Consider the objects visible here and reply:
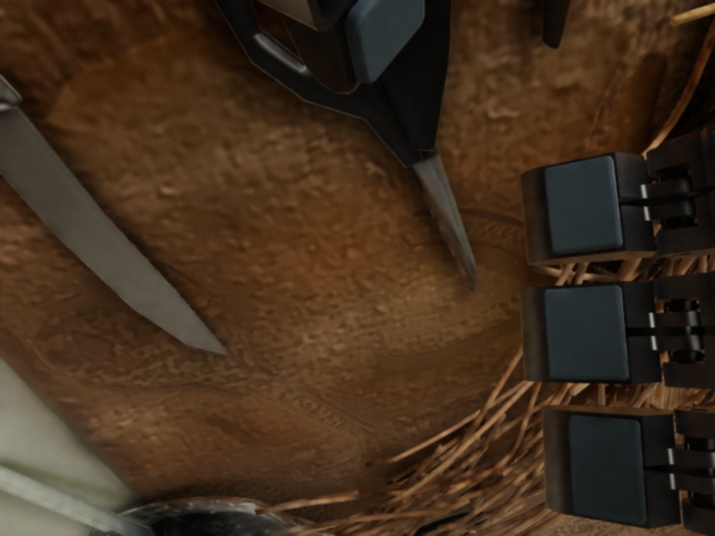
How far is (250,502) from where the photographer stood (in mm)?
270

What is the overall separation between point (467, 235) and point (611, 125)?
0.224ft

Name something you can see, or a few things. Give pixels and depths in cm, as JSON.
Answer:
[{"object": "knife", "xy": [96, 247], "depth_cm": 17.9}]

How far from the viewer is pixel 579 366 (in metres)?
0.128

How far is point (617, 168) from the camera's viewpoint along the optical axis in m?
0.127

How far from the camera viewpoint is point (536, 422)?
0.831 feet

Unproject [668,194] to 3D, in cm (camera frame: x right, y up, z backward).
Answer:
(7.4, 1.8, -12.7)

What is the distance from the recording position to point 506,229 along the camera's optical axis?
224 millimetres

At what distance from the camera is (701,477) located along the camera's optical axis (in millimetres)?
118

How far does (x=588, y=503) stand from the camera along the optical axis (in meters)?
0.122

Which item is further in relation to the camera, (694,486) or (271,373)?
(271,373)

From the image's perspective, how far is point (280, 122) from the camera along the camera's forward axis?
0.574 feet

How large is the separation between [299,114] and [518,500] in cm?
23.3

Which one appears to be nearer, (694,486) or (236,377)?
(694,486)

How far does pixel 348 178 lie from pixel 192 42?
0.223 ft

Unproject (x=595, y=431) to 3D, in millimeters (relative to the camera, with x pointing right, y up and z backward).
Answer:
(55, -38, -123)

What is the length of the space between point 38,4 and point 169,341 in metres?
0.127

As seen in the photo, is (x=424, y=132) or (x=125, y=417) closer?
(x=424, y=132)
